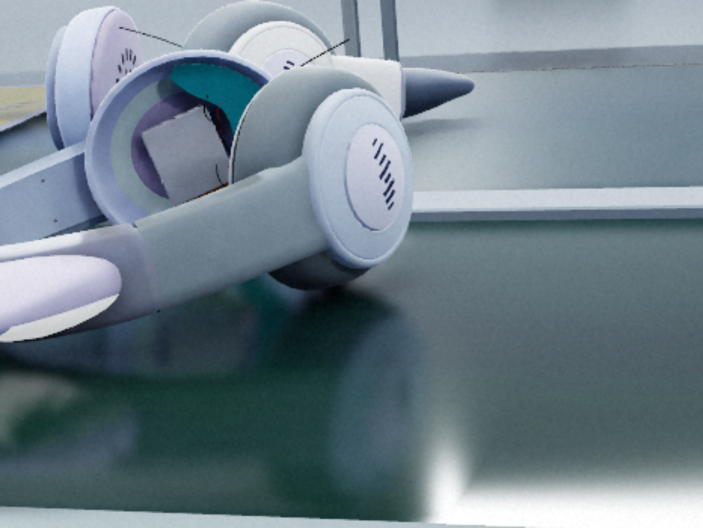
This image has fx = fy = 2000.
What is the direct line distance between the headphones at (293,181) and the point at (296,254)? Report lengths in m. -> 0.028m.
Can you tell how far the headphones at (293,181) is from the camera? Report lengths in m. -> 0.753m.
Estimate the distance from the camera to the point at (278,400). Report lengths in m. -> 0.660m.
